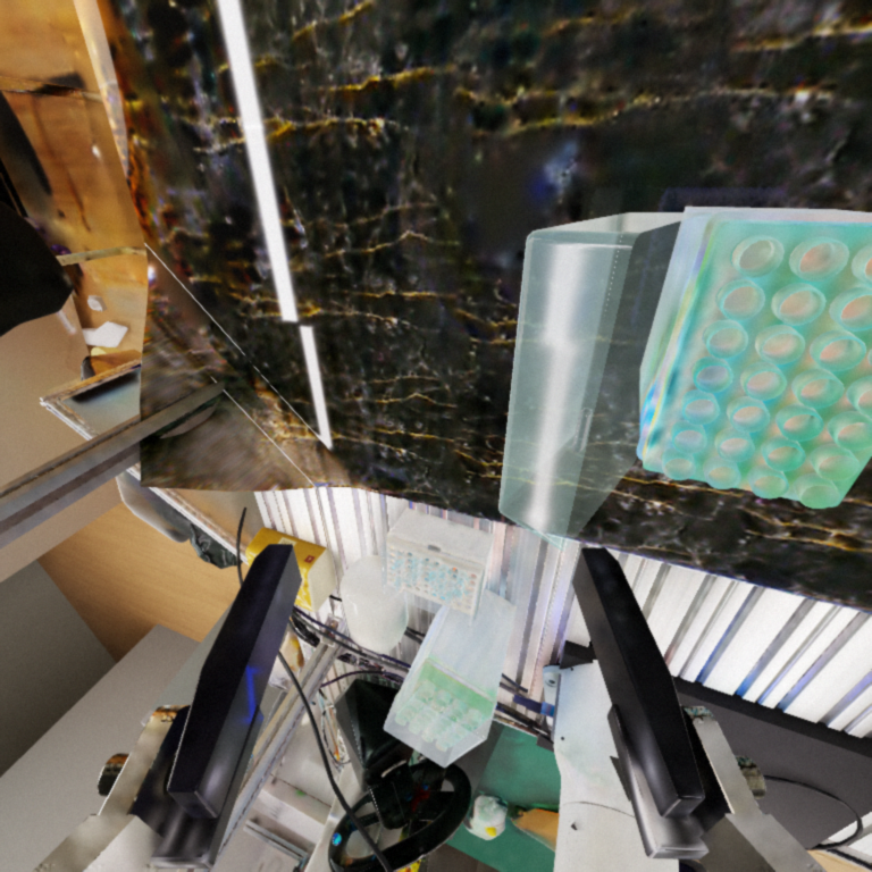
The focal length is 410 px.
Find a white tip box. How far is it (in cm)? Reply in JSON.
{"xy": [420, 554], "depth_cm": 45.0}
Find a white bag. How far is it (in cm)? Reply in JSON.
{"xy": [495, 815], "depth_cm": 94.4}
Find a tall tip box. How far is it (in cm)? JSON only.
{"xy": [447, 667], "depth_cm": 44.1}
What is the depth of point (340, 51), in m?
0.291
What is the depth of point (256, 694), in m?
0.094
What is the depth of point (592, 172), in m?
0.275
